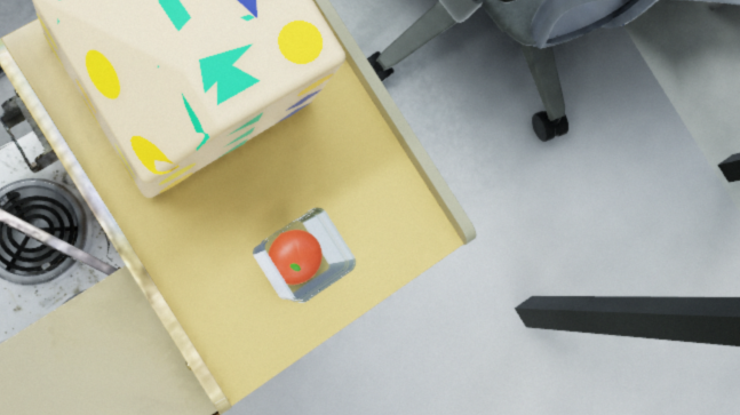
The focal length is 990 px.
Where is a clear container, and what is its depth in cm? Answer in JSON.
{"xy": [339, 254], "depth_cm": 83.9}
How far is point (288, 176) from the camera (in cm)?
91.3
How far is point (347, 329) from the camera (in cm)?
189.9
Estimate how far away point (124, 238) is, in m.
0.851
